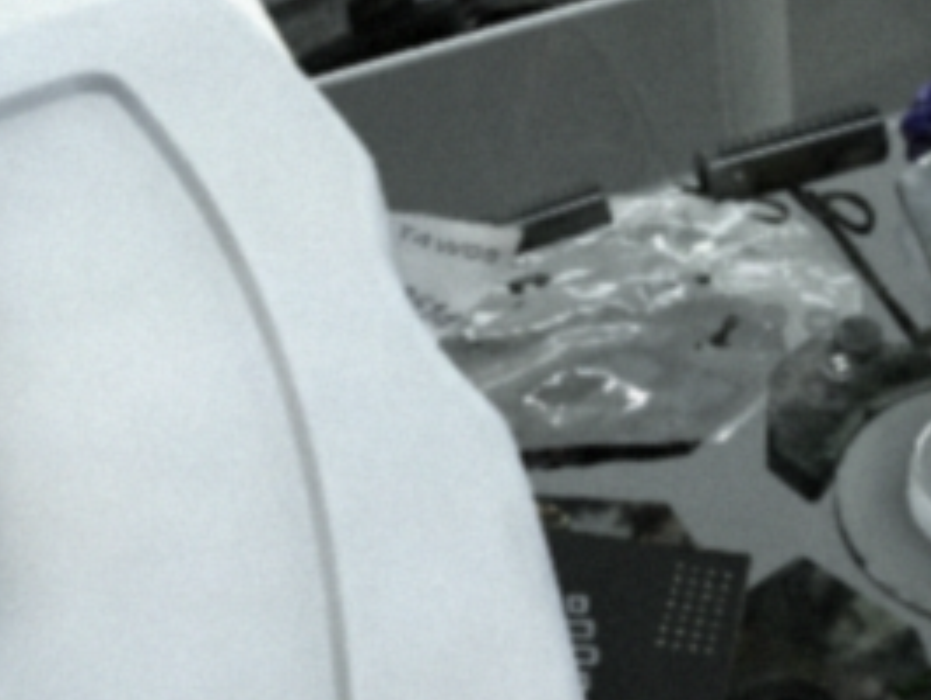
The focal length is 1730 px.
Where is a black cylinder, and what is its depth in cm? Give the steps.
Location: (743, 173)
Edge pixels: (697, 183), (884, 130)
Apparent span = sqrt((884 - 697)**2 + (183 - 130)**2) = 194 px
Physical span ~ 3.4 cm
Distance from the camera = focal length * physical span / apparent span = 1730 * 3.4 / 194 = 30.3 cm
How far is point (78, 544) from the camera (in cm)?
19.2
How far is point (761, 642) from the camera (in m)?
0.241
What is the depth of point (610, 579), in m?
0.236
